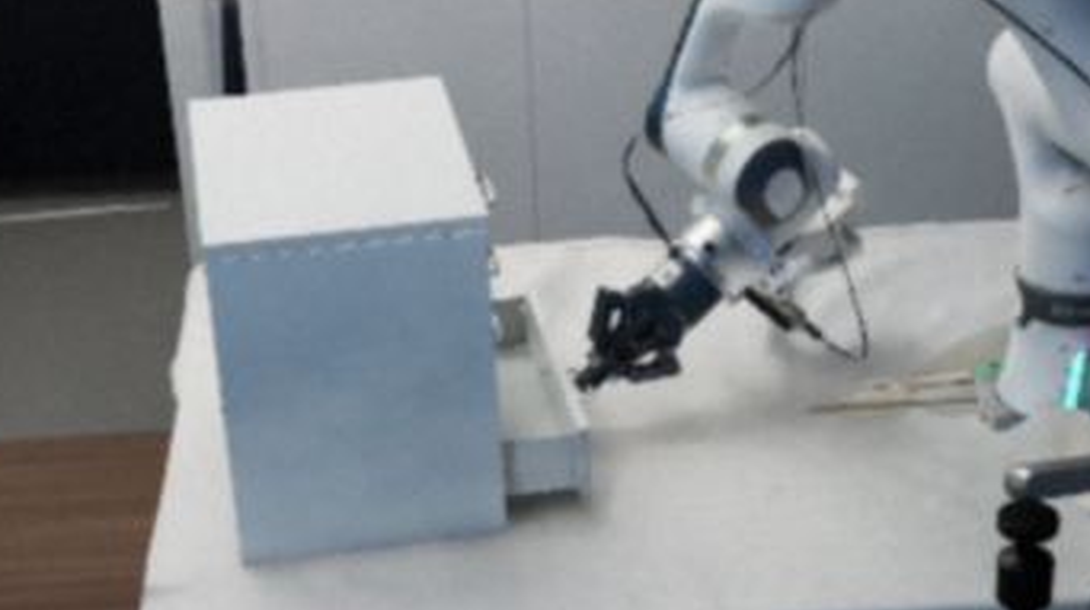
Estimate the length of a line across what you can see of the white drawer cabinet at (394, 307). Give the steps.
Real size ≈ 47.8 cm
Edges: (365, 83), (425, 542)
Size in the image = √((425 − 365)² + (542 − 83)²) = 463 px
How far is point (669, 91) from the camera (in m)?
2.498
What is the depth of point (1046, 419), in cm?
246.3
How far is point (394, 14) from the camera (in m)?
3.430
